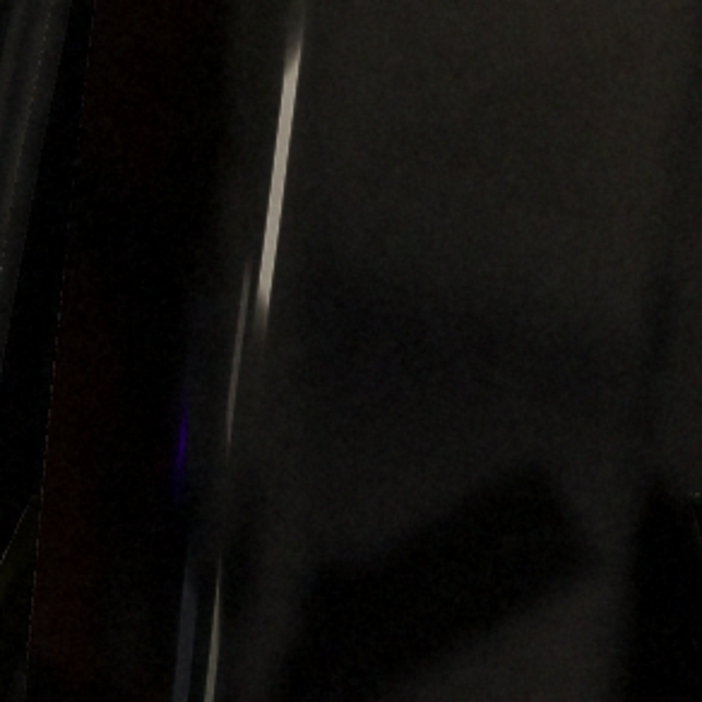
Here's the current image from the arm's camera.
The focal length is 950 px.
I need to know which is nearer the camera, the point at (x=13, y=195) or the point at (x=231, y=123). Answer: The point at (x=231, y=123).
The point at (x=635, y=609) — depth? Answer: 5.6 inches.
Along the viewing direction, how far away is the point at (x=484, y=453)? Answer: 4.6 inches.
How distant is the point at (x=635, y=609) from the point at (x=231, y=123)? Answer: 3.7 inches.
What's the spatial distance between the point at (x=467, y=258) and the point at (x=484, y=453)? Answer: 1.0 inches.
